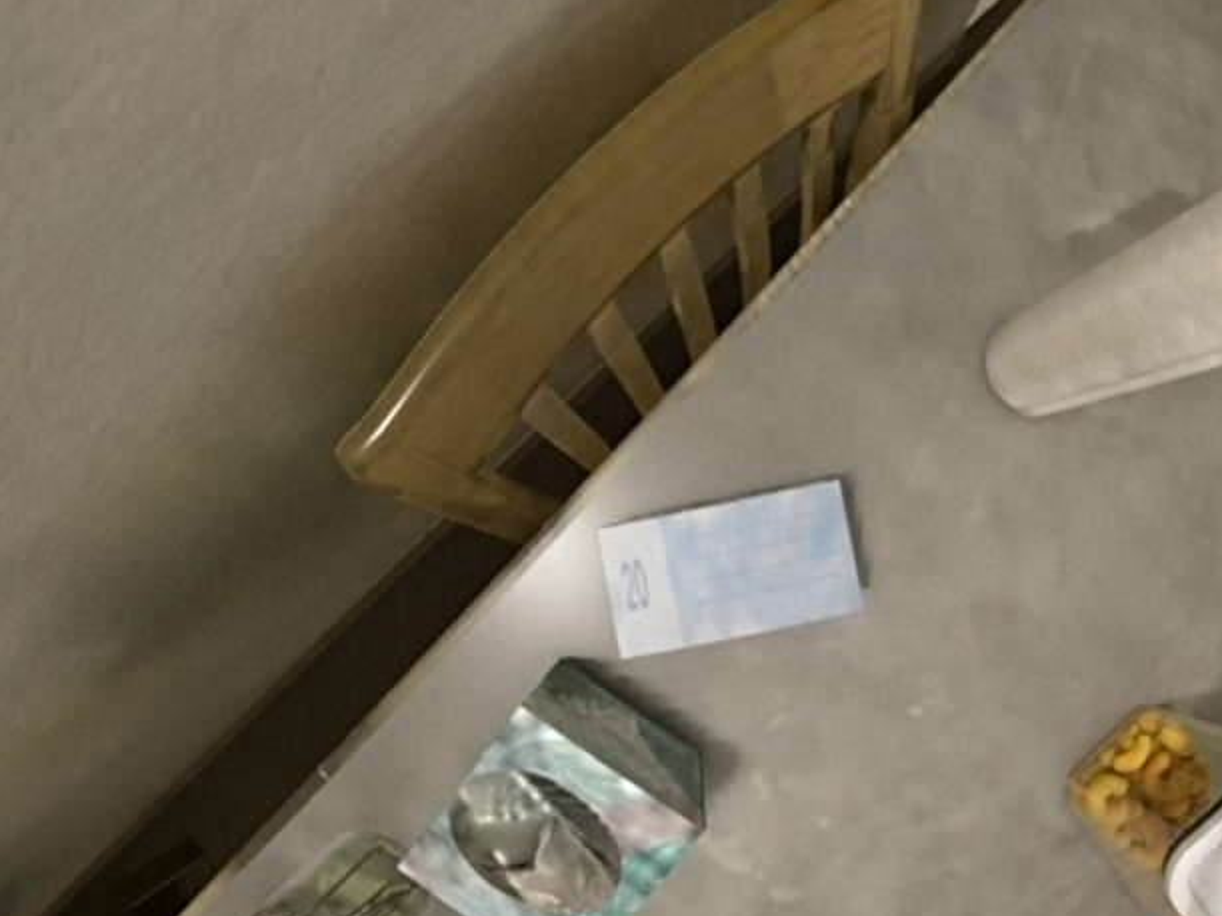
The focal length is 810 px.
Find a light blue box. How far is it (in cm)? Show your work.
Position in the image: (727, 563)
Edges: (608, 593), (851, 545)
Apparent size = √((851 − 608)² + (593 − 545)²) = 248 px
True size ≈ 12.6 cm
Distance from the camera = focal length × true size ÷ apparent size = 810 × 12.6 ÷ 248 = 41.2 cm
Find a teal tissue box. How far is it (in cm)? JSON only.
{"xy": [545, 803], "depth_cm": 34.6}
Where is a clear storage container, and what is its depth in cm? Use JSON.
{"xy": [1133, 823], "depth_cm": 35.0}
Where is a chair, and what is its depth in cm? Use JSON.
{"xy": [789, 95], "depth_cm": 43.3}
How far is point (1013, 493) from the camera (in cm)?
47.6
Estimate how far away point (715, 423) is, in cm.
49.3
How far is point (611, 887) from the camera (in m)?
0.34
